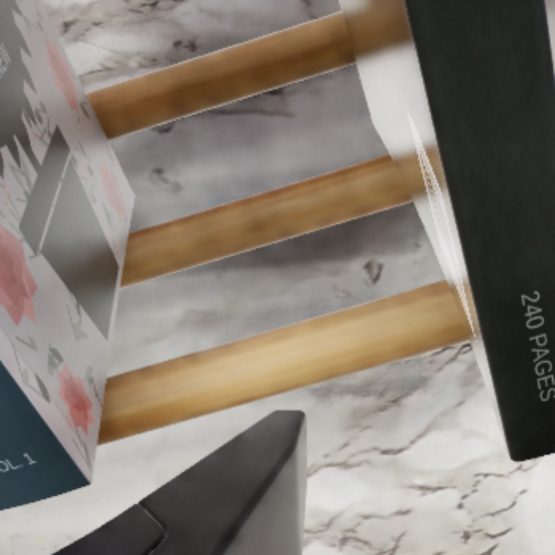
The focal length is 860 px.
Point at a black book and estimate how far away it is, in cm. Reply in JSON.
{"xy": [487, 161], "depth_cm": 11.0}
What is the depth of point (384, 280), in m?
0.286
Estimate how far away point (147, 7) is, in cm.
30.2
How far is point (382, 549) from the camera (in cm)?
27.9
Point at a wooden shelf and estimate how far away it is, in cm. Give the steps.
Location: (223, 388)
Edge pixels: (265, 330), (283, 392)
Apparent span = √((283 - 265)² + (392 - 330)²) = 65 px
Physical span ≈ 1.5 cm
Depth = focal length · physical span / apparent span = 860 · 1.5 / 65 = 19.8 cm
